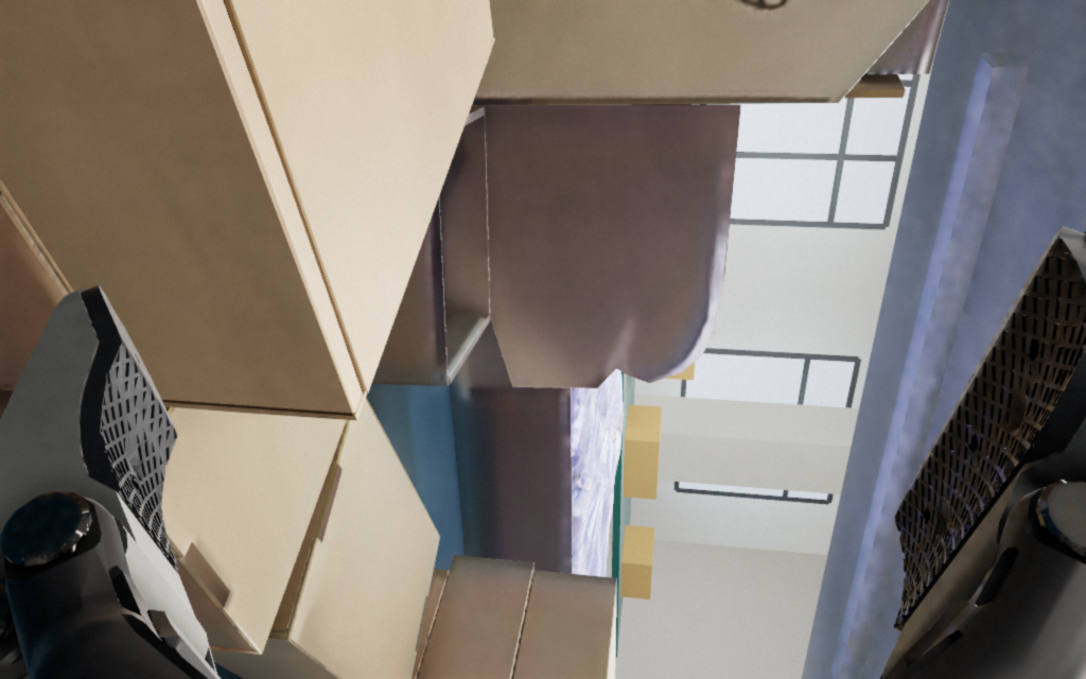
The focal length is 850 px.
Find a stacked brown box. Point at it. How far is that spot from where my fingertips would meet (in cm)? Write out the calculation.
Where the fingertips would meet: at (555, 245), depth ~ 13.2 cm
Stacked brown box: at (469, 604), depth ~ 53.8 cm
Ahead = object depth - fingertip depth = 53.8 - 13.2 = 40.6 cm
Right of the fingertips ~ -4.9 cm
Down from the fingertips ~ 18.3 cm
Straight-line distance = sqrt(ahead**2 + right**2 + down**2) = sqrt(40.6**2 + (-4.9)**2 + 18.3**2) = 44.8 cm
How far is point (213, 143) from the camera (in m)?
0.147
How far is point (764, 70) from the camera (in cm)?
41.8
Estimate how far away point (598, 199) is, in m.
0.575
